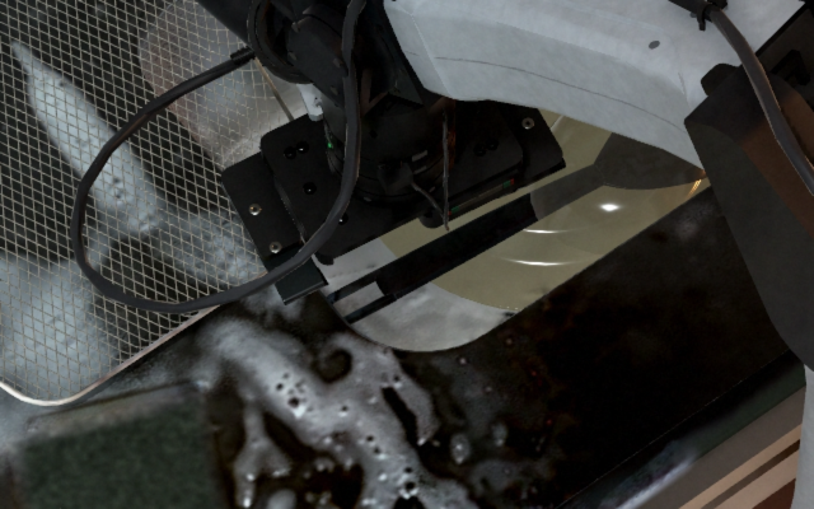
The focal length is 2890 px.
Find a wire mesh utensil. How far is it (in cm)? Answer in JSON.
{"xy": [22, 397], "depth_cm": 138.9}
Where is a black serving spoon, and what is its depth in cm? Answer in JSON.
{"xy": [455, 242], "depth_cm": 154.7}
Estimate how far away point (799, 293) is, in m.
0.97
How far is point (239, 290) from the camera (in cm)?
116.3
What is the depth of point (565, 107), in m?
1.06
